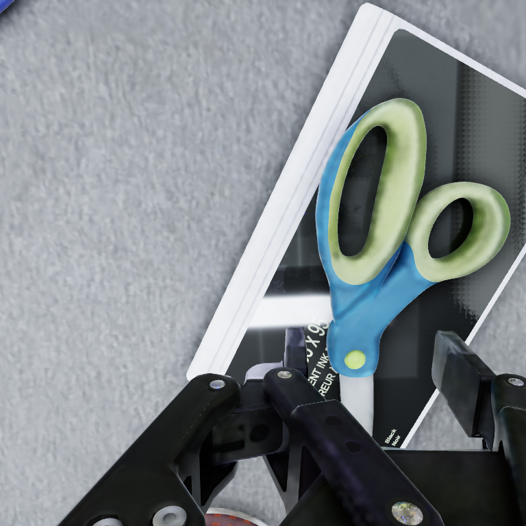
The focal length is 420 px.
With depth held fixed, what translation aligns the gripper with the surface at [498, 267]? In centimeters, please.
Right 7 cm and up 2 cm
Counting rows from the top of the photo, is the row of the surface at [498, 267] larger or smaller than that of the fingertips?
Smaller
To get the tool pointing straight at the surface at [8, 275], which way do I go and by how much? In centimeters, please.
Left 17 cm and up 2 cm
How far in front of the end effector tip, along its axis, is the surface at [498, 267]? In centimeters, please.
4 cm
